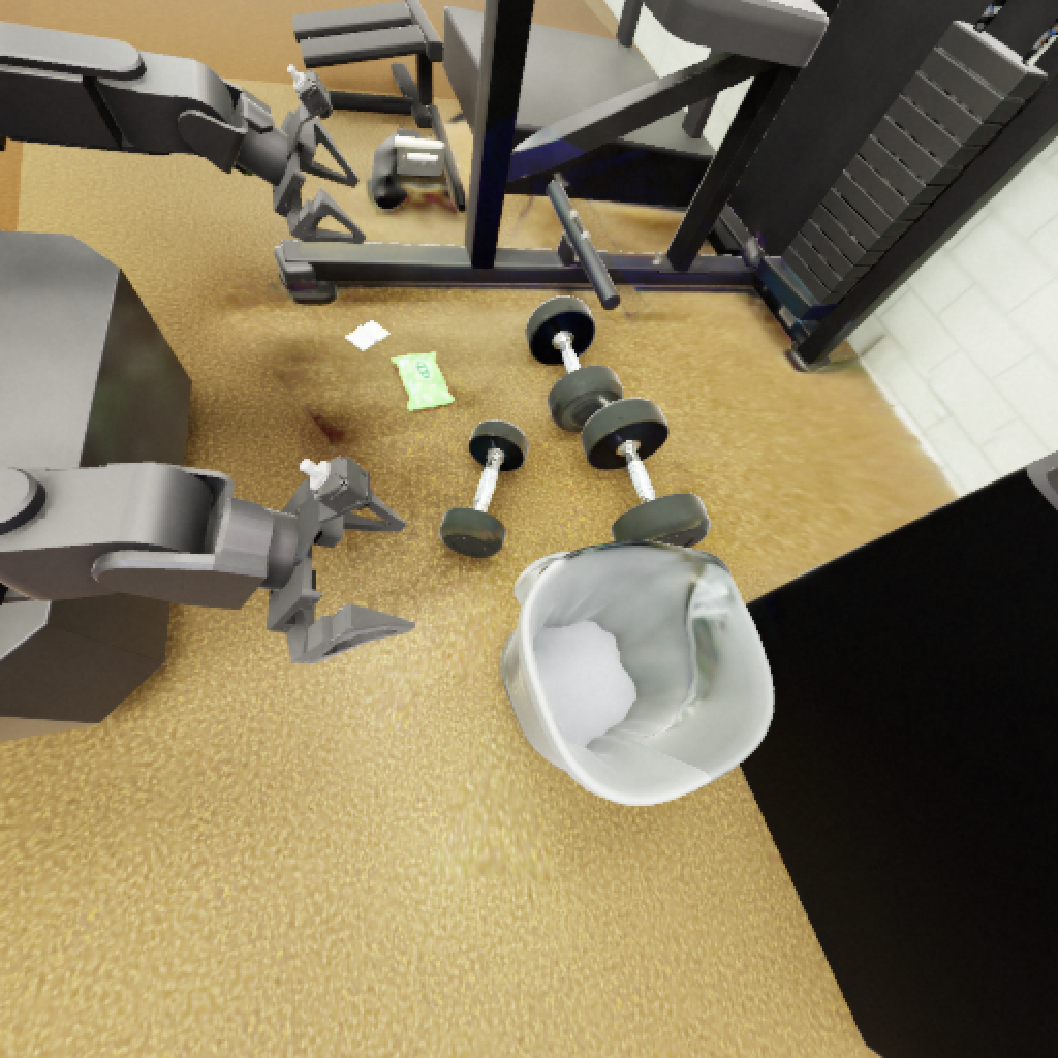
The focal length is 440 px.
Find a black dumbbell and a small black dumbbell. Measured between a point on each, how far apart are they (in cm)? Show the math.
Black dumbbell: pixel (585, 389), depth ≈ 83.8 cm
Small black dumbbell: pixel (486, 437), depth ≈ 79.7 cm
Offset in the image plane ≈ 20.8 cm
Depth offset = 83.8 - 79.7 = 4.1 cm
Total distance = sqrt(offset in the image plane^2 + depth offset^2) = sqrt(20.8^2 + 4.1^2) = 21.2 cm
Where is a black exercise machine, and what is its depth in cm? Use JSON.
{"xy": [397, 151], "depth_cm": 118.9}
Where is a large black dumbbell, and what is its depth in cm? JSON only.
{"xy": [623, 443], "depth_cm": 85.4}
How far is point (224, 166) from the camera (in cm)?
50.1
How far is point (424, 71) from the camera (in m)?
1.284
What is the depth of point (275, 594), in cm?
32.9
